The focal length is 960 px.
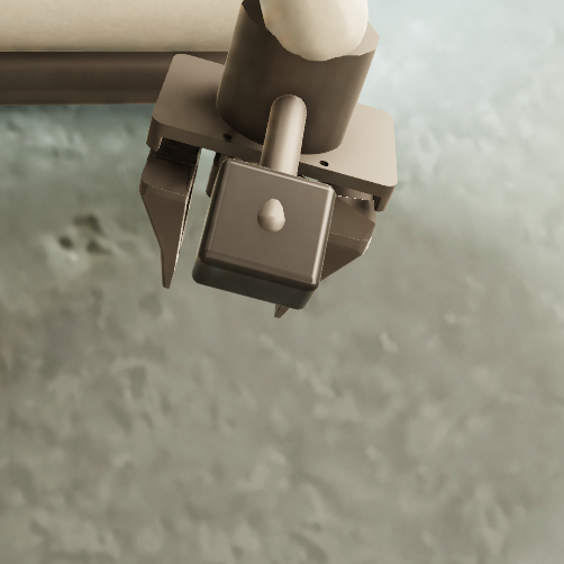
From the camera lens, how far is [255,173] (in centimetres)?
33.0

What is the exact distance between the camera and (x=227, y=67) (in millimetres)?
381

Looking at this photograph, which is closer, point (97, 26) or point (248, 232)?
point (248, 232)

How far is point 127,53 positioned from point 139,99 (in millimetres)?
45

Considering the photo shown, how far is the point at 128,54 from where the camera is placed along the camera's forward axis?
0.676 meters

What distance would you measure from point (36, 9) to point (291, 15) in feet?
1.020

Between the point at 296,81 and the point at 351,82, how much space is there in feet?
0.075

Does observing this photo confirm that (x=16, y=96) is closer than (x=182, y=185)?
No

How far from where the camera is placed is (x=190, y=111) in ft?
1.263

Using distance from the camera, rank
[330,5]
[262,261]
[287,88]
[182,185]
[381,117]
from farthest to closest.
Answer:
[381,117] → [182,185] → [287,88] → [330,5] → [262,261]

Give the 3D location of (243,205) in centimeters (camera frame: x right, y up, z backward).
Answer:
(-1.3, 2.6, -32.4)

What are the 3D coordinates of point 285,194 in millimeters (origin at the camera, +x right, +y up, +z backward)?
(1, 30, -329)

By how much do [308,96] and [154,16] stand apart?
283mm

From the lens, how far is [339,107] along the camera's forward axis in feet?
1.232

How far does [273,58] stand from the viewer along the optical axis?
1.179ft

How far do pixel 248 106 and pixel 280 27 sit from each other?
0.038 meters

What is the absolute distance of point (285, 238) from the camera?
12.68 inches

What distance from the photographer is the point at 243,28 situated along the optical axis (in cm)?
36.7

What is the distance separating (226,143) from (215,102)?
0.030 metres

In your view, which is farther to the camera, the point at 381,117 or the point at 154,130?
the point at 381,117

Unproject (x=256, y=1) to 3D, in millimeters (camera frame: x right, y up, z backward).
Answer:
(-10, 111, -375)

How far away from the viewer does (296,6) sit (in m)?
0.336

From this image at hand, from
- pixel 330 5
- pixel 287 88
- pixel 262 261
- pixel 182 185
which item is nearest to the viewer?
pixel 262 261
